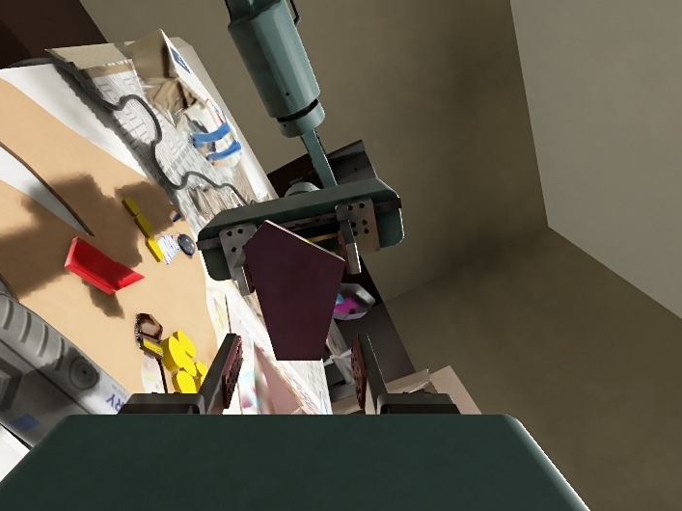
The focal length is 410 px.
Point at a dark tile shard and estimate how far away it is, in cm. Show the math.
Location: (287, 290)
Opposite edges: (271, 345), (299, 236)
Apparent span = sqrt((299 - 271)**2 + (345 - 236)**2) = 113 px
True span ~ 6.7 cm
Distance = focal length * true span / apparent span = 410 * 6.7 / 113 = 24.3 cm
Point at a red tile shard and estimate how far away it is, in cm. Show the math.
Location: (93, 260)
Opposite edges: (69, 250), (127, 286)
Apparent span = sqrt((127 - 69)**2 + (286 - 250)**2) = 68 px
True span ~ 5.3 cm
Distance = focal length * true span / apparent span = 410 * 5.3 / 68 = 32.0 cm
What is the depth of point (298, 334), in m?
0.240
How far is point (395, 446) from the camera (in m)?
0.116
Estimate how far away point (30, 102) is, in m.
0.335
